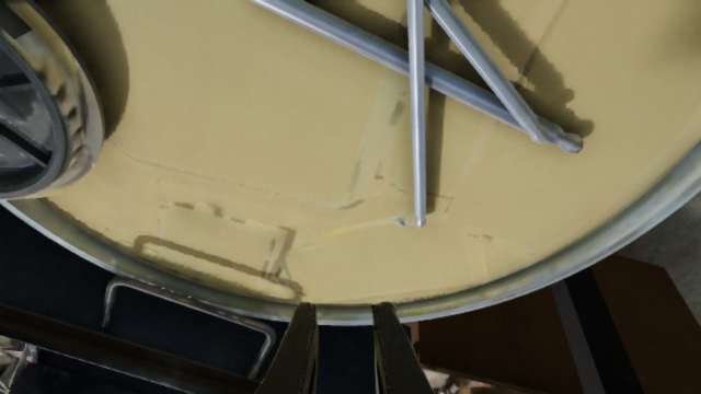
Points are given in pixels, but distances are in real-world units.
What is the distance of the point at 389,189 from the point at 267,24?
0.098m

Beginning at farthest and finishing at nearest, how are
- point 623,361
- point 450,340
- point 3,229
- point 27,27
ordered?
point 450,340 → point 623,361 → point 3,229 → point 27,27

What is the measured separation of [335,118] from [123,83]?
0.101m

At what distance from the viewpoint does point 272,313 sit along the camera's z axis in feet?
0.957

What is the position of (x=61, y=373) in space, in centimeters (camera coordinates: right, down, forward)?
(-34.5, 21.2, 53.2)

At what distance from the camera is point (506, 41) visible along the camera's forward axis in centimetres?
17.9

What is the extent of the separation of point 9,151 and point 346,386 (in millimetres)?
258

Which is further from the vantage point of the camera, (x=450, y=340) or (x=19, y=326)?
(x=450, y=340)

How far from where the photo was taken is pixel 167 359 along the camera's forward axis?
0.965 feet

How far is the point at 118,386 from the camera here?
0.553m

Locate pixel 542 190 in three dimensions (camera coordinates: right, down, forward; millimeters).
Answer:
(95, -3, 221)

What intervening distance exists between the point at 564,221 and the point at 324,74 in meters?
0.144

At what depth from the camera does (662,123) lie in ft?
0.632

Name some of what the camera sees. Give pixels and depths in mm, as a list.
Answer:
- hex key (416, 19): 160 mm

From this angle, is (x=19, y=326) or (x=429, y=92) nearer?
(x=429, y=92)

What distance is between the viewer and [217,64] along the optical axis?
19.8cm

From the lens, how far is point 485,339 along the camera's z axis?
730 mm

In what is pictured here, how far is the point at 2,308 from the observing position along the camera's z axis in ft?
0.916
